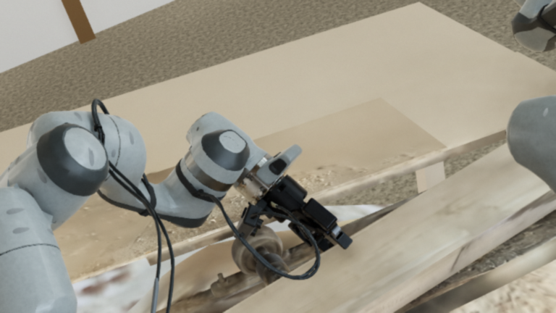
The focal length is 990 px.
What depth does the camera see the spot at (460, 176) at? approx. 6.0 feet
What's the camera depth reading for the spot at (230, 151)? approx. 5.5 feet
For this image, determine the depth of the spot at (61, 307). approx. 3.9 feet
Is distance camera to the spot at (506, 240) smaller than 10 feet? True or false? true
Is it more than 4 feet from the camera to the spot at (550, 47)? True or false? true
What's the z-distance of the spot at (218, 129) from the camera? approx. 5.7 feet
